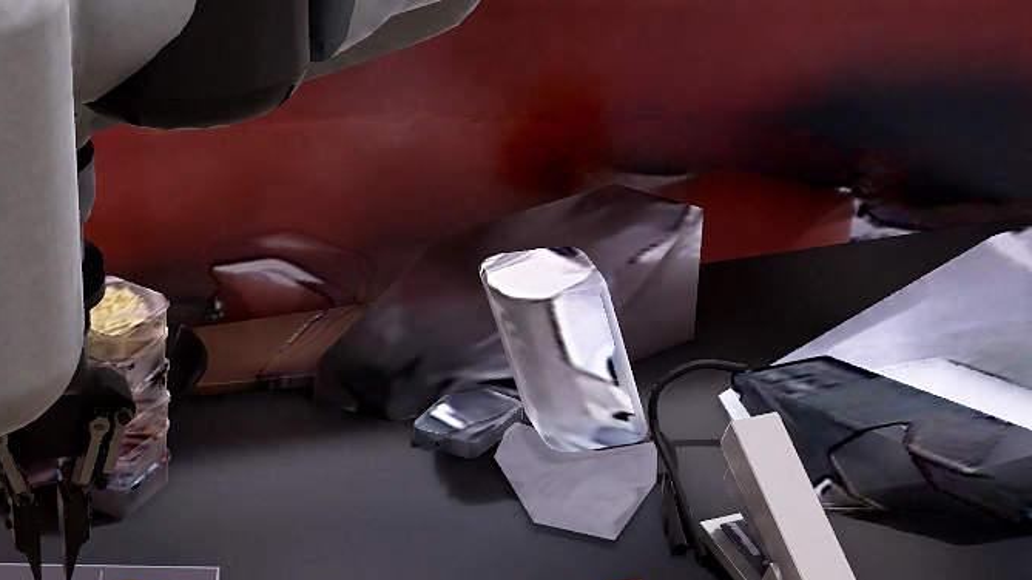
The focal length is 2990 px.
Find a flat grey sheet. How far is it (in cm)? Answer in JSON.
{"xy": [599, 499], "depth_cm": 183.3}
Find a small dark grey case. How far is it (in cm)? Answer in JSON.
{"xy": [438, 428], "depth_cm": 188.2}
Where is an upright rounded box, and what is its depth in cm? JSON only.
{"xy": [573, 395], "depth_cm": 183.6}
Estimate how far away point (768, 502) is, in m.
1.72
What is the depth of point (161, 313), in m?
1.77
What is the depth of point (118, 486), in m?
1.81
